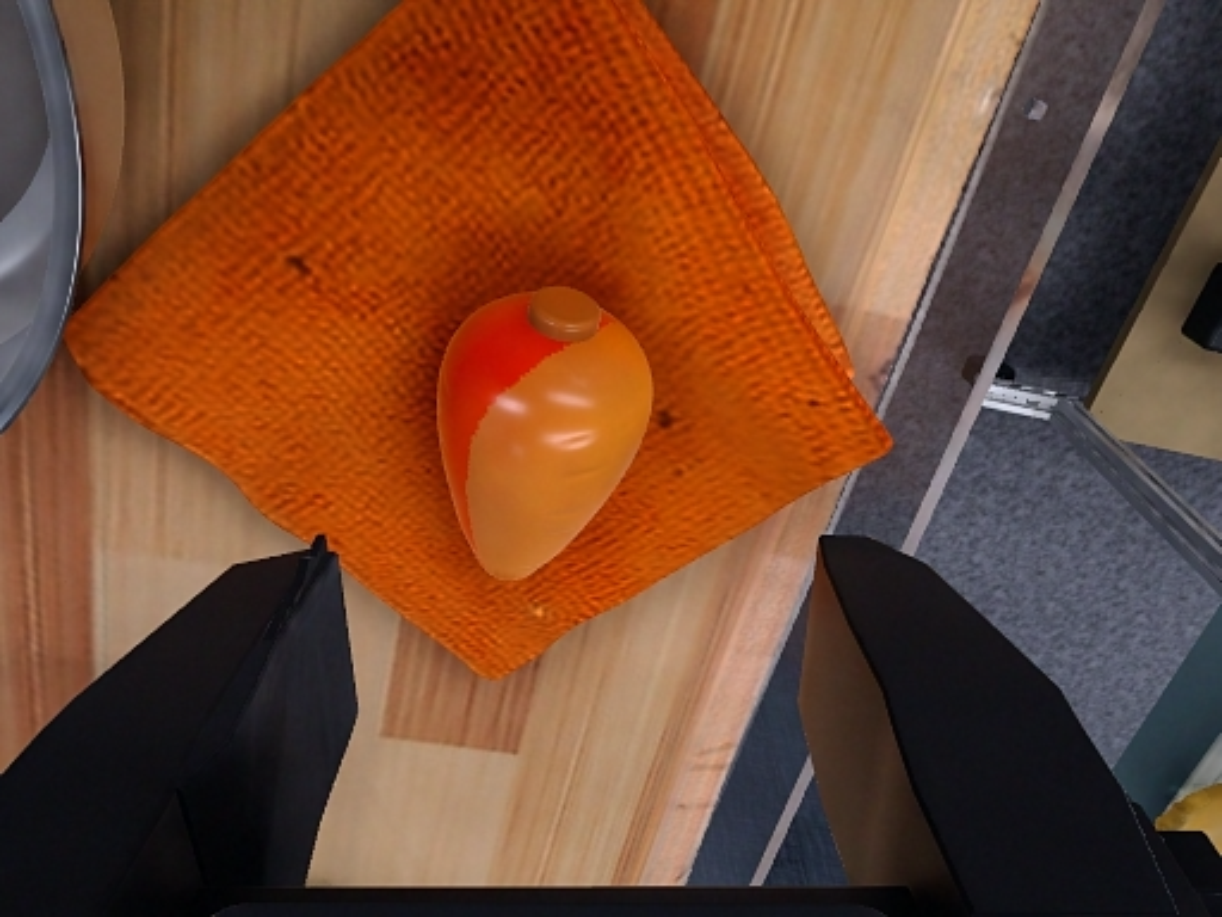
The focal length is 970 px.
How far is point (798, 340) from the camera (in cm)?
15.6
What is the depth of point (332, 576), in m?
0.102
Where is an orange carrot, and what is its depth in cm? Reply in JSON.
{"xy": [557, 371], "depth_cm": 13.4}
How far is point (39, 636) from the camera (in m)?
0.197
